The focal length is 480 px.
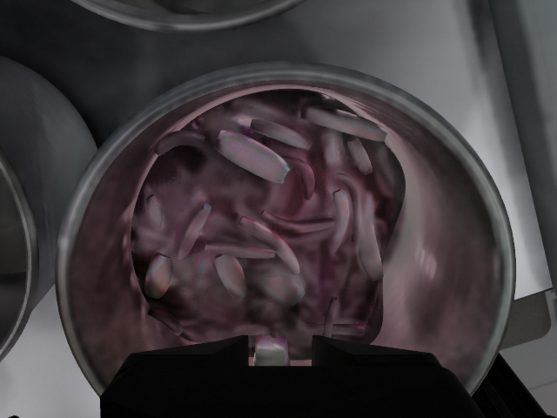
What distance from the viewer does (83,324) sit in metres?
0.15

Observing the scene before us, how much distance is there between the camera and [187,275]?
0.18 m

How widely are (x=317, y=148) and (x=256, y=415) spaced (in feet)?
0.34

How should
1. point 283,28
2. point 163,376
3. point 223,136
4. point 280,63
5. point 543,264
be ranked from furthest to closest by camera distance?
point 543,264 > point 283,28 > point 223,136 > point 280,63 > point 163,376

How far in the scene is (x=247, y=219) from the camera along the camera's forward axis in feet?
0.55

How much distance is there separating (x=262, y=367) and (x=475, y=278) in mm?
95

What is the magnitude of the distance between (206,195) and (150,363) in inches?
3.22

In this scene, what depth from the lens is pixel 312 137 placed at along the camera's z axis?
170 mm

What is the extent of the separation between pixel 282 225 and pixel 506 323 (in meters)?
0.08

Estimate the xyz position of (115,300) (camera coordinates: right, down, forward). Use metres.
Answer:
(-0.059, 0.033, 0.176)

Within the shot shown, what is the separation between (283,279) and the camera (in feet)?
0.59

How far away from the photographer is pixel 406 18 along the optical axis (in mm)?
211

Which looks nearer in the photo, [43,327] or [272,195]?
[272,195]

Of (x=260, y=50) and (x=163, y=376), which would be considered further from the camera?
(x=260, y=50)

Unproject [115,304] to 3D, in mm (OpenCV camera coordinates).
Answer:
(-59, 35, 176)

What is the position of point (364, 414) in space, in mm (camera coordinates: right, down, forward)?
(15, 36, 85)

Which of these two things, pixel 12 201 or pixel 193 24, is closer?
pixel 193 24

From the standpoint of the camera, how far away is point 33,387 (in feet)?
0.87

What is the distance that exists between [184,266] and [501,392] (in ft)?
2.26

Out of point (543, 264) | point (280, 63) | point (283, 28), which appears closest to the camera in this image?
point (280, 63)

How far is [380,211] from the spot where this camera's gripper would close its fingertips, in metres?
0.07

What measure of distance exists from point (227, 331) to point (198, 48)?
12.2cm

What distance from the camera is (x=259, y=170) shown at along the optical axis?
0.516ft

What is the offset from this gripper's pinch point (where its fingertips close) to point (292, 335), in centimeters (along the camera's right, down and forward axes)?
(0.5, -0.2, 1.7)

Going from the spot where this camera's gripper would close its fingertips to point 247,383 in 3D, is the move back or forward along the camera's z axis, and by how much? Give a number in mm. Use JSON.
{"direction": "back", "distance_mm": 83}

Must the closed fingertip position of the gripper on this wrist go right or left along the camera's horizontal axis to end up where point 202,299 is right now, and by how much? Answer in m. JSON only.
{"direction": "left", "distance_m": 0.030}

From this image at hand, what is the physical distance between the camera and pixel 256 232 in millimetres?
169
